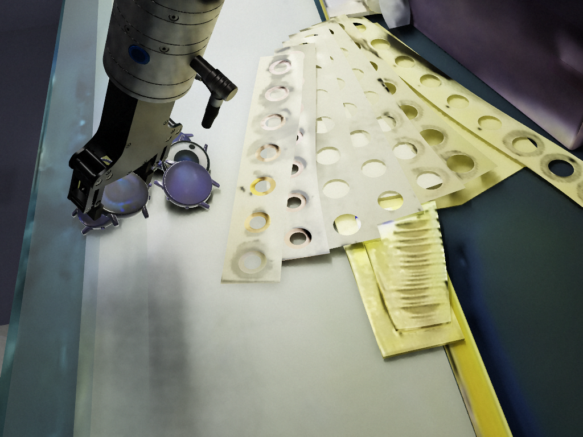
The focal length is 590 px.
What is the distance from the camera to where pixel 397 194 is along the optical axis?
0.560m

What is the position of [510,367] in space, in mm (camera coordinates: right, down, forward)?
(172, 117, 462)

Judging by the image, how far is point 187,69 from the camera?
0.347 m

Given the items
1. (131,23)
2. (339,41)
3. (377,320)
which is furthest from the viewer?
(339,41)

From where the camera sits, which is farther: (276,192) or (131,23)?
(276,192)

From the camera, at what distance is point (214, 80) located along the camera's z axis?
0.340m

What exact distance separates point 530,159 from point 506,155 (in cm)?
2.3

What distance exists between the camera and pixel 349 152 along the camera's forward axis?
23.36 inches

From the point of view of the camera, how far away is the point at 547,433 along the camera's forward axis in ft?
1.406

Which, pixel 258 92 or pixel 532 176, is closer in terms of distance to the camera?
pixel 532 176

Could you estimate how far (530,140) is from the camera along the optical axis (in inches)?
24.21

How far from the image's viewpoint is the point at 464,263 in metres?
0.526

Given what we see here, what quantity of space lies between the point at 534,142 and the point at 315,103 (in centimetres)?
23.4

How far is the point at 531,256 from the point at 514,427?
0.159m

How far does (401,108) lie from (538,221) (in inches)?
7.23

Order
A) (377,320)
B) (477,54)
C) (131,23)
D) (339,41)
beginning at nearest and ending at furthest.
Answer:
(131,23) < (377,320) < (477,54) < (339,41)

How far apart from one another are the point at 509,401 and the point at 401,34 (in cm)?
47.9

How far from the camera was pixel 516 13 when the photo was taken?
586 millimetres

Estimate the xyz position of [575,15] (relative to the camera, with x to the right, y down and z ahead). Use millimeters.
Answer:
(259, -185, 536)

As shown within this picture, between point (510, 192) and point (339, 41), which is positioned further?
point (339, 41)

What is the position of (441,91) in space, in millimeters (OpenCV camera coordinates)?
(169, -143, 662)

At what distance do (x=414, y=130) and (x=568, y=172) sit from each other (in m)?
0.156

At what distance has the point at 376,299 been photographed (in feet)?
1.622
